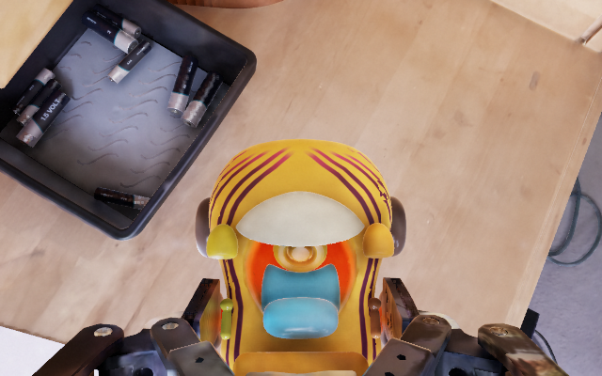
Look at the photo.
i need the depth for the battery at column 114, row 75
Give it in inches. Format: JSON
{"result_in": 15.0}
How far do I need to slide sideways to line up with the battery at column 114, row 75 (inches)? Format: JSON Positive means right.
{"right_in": -6.1}
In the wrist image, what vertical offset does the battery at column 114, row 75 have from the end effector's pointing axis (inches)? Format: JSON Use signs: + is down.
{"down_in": -3.9}
